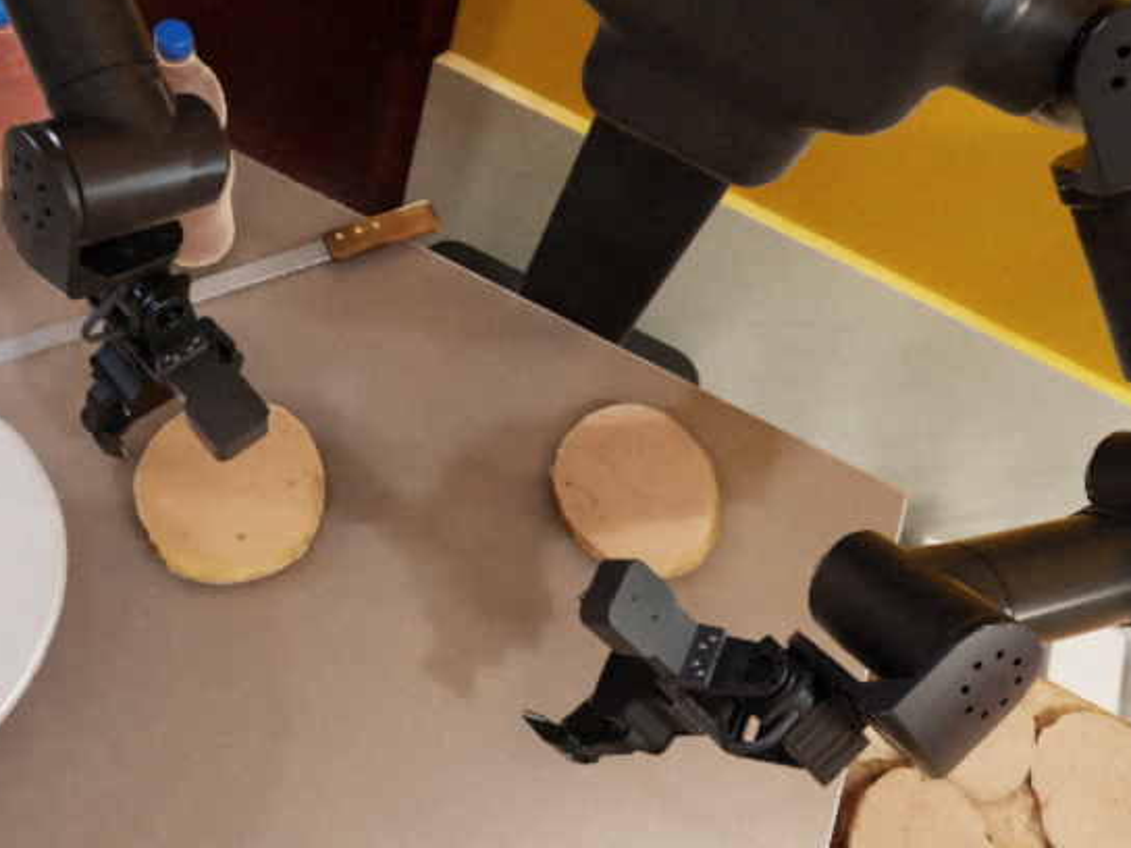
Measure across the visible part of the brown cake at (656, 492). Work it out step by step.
Actual size ~ 16.5 cm
Edge pixels: (551, 467), (719, 507)
Size in pixels = sqrt((719 - 551)**2 + (507 - 467)**2) = 173 px
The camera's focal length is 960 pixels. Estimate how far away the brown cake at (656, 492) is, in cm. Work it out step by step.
Distance = focal length * actual size / size in pixels = 960 * 16.5 / 173 = 91.6 cm
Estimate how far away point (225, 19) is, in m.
1.812
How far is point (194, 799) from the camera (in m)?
0.738
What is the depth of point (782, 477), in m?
0.961
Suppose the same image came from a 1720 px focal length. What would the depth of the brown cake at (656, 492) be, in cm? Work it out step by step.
Distance = focal length * actual size / size in pixels = 1720 * 16.5 / 173 = 164.0 cm
